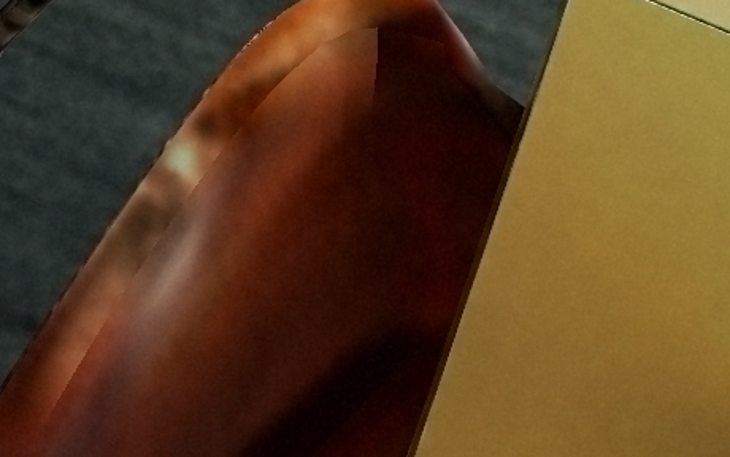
### How far does the camera sit from the spot at column 386, row 349? Answer in metres. A rough figure will do.
approx. 2.8 metres

### The spot at column 192, row 380 — depth? Answer in metres. A rough figure will do.
approx. 2.6 metres

### Let me know the depth of the spot at column 357, row 184. Answer in metres. A rough figure will do.
approx. 2.7 metres

### is the spot at column 656, row 23 further away than 1 metre from cam
yes

### In three-dimensional space, how far apart are the spot at column 656, row 23 and the spot at column 357, row 184? Answer in metres. A rough figure will do.
approx. 0.2 metres

